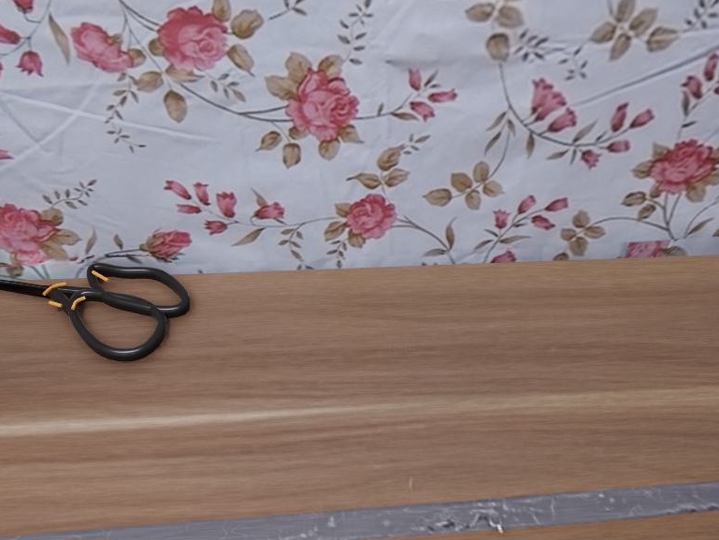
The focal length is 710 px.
Input: If I'm looking through this camera, how far away is the spot at (293, 14) (centimeters)?
Output: 52.4 centimetres
Input: Work out how far the black scissors @ (159, 314) is from the camera's viewpoint. Give it in centimeters.
Output: 60.9 centimetres
Input: what depth is the spot at (265, 375) at
Give it in centimeters.
Output: 57.2 centimetres
Input: Check if the spot at (62, 508) is closer to camera than the spot at (325, 352). Return a boolean.
Output: True
Input: Estimate the camera's range to the spot at (612, 194). Give it in centimeters.
Output: 65.9 centimetres
Input: Estimate the distance from the camera to the spot at (326, 126). Give it in centimeters.
Output: 58.7 centimetres
Input: Measure the black scissors @ (159, 314) to the spot at (325, 352), straight line. Give it in centimeters.
Output: 14.7 centimetres
Input: Need depth of the spot at (110, 265) from the camera. Give it in centimeters.
Output: 65.8 centimetres
